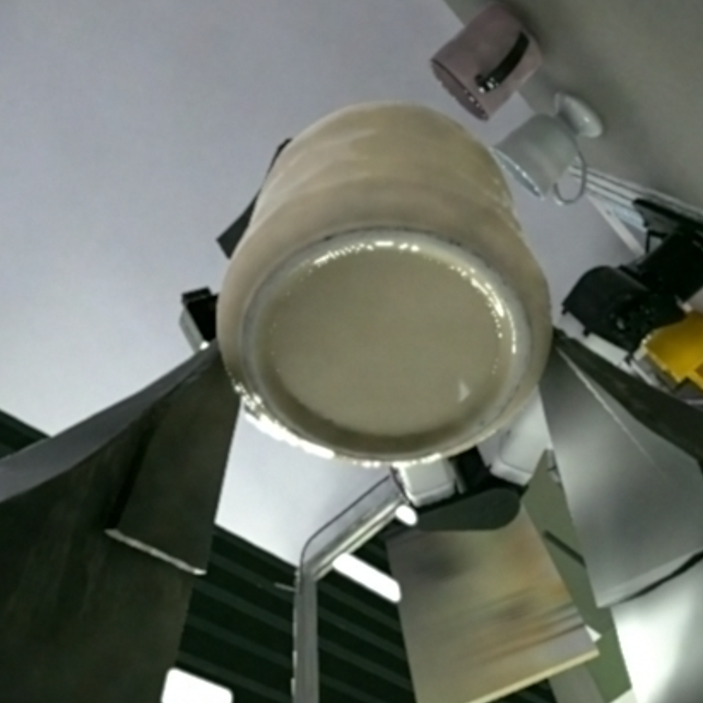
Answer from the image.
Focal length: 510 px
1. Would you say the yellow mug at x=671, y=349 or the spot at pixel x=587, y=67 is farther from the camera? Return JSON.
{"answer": "yellow mug at x=671, y=349"}
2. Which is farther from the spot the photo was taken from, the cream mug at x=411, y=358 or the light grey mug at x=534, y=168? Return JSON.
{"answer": "light grey mug"}
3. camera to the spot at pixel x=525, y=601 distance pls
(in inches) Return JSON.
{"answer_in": 36.9}
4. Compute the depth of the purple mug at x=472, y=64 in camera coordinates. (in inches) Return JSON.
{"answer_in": 17.1}
